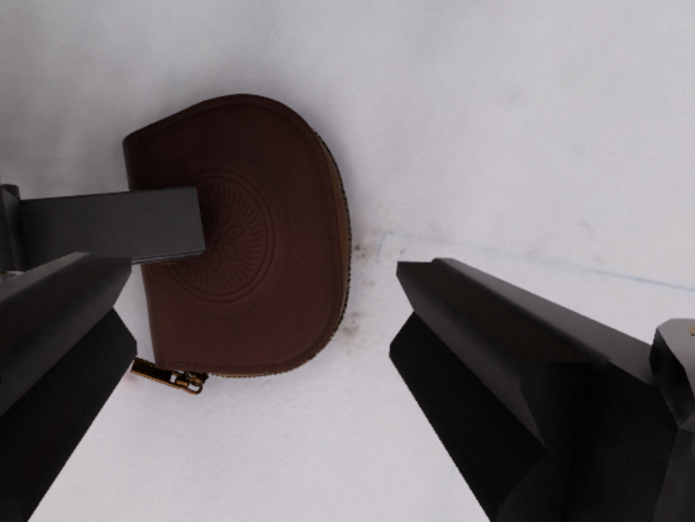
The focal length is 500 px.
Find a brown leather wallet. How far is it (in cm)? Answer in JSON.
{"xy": [260, 289], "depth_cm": 19.2}
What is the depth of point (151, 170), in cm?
19.8
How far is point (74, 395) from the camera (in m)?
0.08
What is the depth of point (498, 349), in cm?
5.9
